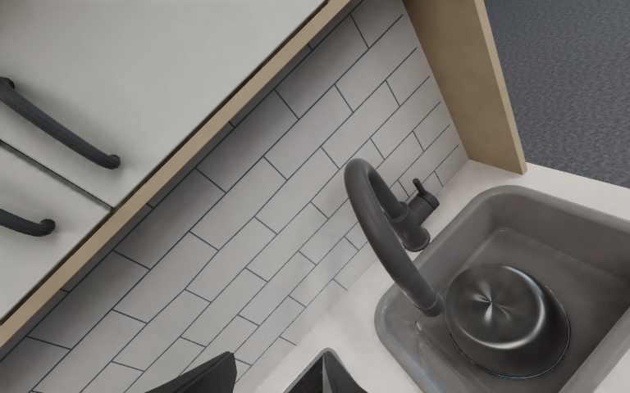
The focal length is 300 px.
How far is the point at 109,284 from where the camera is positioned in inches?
10.47

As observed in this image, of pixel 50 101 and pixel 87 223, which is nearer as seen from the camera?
pixel 50 101

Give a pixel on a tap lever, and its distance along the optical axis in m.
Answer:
[426,196], 0.363 m

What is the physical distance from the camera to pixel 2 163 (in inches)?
6.20

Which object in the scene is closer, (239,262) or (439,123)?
(239,262)

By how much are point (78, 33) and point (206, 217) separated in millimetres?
168

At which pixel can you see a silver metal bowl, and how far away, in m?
[525,312], 0.290 m

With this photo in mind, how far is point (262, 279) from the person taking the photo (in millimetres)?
339

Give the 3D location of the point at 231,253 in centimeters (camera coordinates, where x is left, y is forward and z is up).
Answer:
(8.6, 30.9, -5.9)

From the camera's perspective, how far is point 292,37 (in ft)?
0.662

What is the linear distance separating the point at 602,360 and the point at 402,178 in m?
0.238

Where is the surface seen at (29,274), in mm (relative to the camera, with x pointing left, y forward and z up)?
(173, 181, -47)

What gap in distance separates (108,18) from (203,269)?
222mm

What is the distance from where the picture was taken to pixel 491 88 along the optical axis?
0.294 meters

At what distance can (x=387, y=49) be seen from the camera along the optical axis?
30.4cm

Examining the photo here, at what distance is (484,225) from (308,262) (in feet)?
0.764

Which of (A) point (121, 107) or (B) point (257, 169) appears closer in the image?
(A) point (121, 107)

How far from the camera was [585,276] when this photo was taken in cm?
32.0

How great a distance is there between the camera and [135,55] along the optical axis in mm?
166
